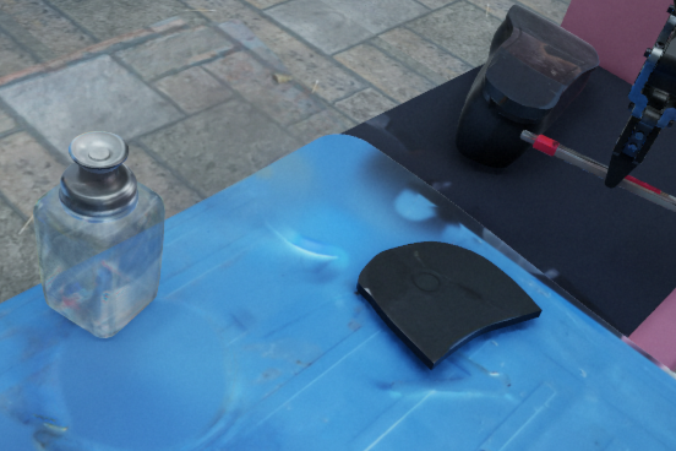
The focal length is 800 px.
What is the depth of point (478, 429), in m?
0.461
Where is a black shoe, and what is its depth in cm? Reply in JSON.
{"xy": [545, 66], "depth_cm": 72.9}
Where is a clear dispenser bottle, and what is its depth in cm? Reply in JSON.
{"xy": [74, 262], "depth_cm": 42.2}
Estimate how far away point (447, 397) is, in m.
0.474
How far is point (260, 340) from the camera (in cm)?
48.0
